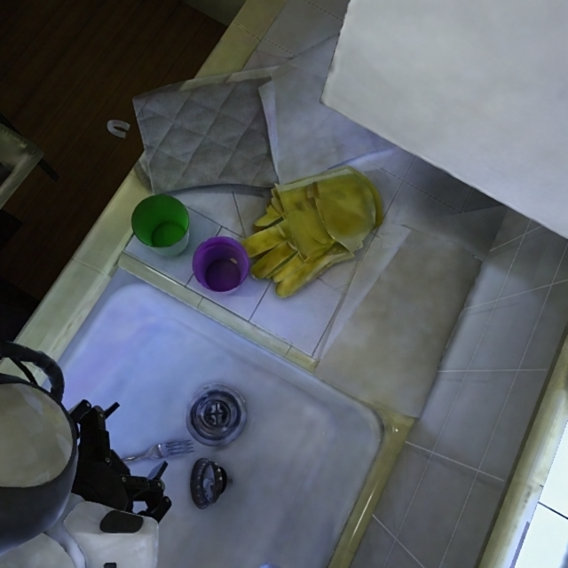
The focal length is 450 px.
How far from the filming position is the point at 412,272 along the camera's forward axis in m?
0.706

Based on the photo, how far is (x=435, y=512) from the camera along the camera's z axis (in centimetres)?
49.7

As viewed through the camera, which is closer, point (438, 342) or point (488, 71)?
point (488, 71)

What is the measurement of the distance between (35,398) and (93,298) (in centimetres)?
42.5

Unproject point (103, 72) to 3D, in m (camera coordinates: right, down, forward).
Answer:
(-0.695, -0.815, 1.719)

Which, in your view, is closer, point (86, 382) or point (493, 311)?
point (493, 311)

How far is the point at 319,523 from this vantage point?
2.297ft

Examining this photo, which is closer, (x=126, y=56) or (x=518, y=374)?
(x=518, y=374)

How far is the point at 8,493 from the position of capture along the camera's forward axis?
220 mm

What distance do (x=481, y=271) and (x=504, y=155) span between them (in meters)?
0.445

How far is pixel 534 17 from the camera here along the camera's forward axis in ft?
0.730

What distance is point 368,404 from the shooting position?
0.680 m

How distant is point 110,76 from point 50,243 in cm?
68.9

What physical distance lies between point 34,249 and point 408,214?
135.9 cm

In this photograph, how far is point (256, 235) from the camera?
0.659m

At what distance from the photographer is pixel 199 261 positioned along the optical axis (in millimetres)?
629

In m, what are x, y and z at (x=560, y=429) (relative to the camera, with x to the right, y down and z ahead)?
(0.254, 0.134, 0.410)
